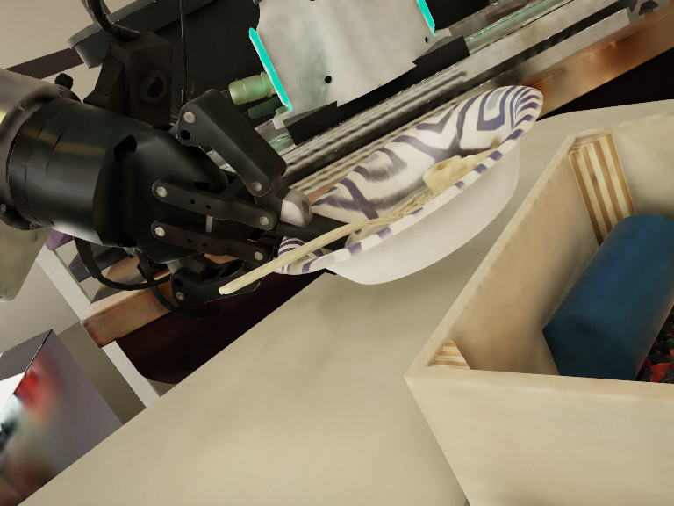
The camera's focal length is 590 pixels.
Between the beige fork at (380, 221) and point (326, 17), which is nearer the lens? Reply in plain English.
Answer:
The beige fork at (380, 221) is in front.
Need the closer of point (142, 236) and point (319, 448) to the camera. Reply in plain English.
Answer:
Point (319, 448).
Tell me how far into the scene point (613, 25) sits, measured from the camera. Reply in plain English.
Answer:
Its depth is about 50.2 centimeters.
